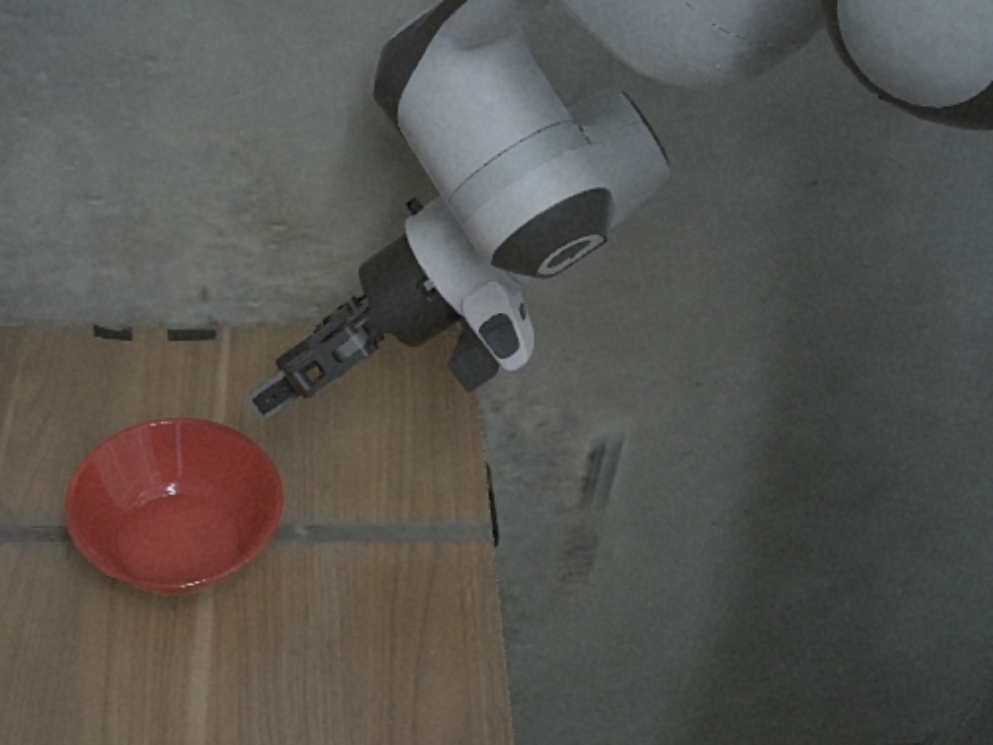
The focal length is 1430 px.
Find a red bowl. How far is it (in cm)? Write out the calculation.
Pixel: (178, 487)
Endpoints: (65, 506), (283, 506)
Size in the image = 283 − 65 = 218 px
Physical size ≈ 16.0 cm
Distance from the camera = focal length × physical size / size in the image = 1430 × 16.0 / 218 = 105.0 cm
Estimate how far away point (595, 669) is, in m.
1.667
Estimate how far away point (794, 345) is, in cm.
128.5
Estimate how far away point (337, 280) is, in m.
1.226
